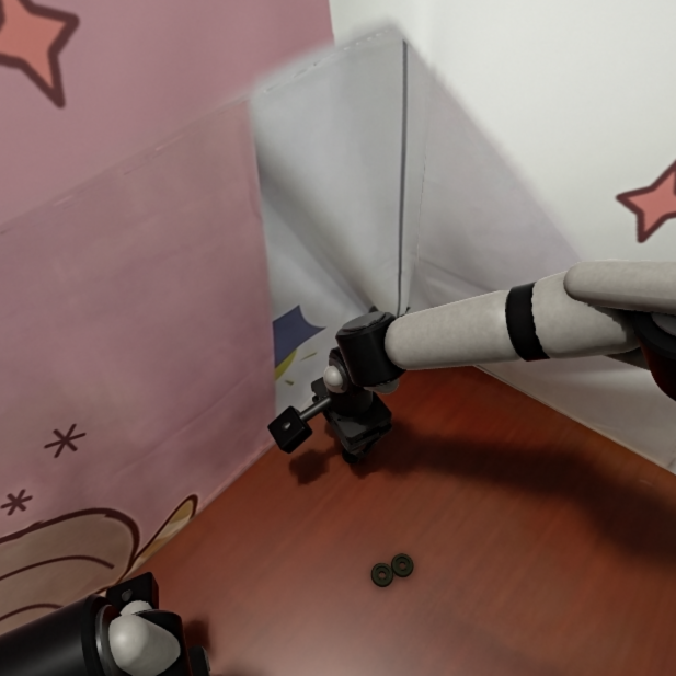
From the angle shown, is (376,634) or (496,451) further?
(496,451)

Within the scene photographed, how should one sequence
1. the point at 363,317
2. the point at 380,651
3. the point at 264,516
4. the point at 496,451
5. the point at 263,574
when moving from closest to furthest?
the point at 363,317, the point at 380,651, the point at 263,574, the point at 264,516, the point at 496,451

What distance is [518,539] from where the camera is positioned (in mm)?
684

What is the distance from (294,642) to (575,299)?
502mm

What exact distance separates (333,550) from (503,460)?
0.274 meters

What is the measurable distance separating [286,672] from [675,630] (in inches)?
17.56

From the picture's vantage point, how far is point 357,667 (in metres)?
0.597

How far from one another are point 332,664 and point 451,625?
145mm

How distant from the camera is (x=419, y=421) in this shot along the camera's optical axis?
0.814m

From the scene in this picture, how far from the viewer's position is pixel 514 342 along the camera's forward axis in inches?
16.43

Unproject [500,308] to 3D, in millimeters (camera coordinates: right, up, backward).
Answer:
(131, 24, -426)

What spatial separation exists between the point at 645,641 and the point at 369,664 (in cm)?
31.4

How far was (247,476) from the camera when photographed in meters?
0.765

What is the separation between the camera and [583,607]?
2.056ft

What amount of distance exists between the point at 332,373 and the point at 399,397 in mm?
301

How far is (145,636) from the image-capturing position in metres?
0.302

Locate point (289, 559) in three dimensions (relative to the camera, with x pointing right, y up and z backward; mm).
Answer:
(-62, -286, -682)

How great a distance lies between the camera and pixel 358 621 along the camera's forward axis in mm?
629

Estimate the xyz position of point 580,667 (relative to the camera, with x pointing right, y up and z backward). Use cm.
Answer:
(26.8, -36.5, -58.6)

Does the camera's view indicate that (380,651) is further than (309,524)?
No

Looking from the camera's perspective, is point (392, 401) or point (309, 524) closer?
point (309, 524)

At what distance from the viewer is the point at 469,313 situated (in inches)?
17.38

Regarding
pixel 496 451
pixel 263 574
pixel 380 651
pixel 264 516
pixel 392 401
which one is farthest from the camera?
pixel 392 401
